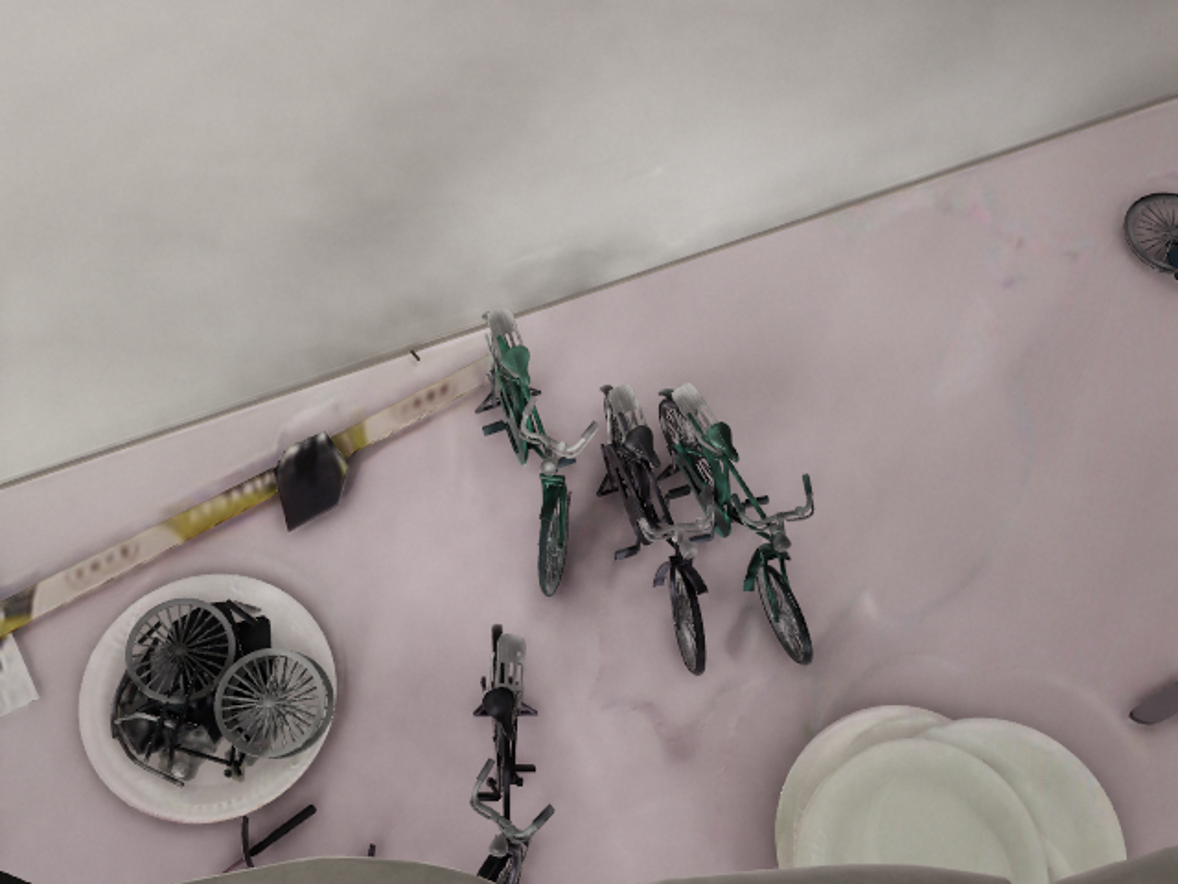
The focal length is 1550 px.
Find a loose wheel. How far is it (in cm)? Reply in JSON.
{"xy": [177, 651], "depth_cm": 90.7}
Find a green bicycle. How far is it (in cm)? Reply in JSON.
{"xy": [683, 402], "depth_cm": 91.4}
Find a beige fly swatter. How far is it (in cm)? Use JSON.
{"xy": [240, 494], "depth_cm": 96.3}
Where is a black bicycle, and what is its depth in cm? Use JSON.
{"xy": [634, 441], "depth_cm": 88.8}
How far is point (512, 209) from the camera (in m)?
0.92
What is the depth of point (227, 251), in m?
0.84
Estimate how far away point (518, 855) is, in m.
0.82
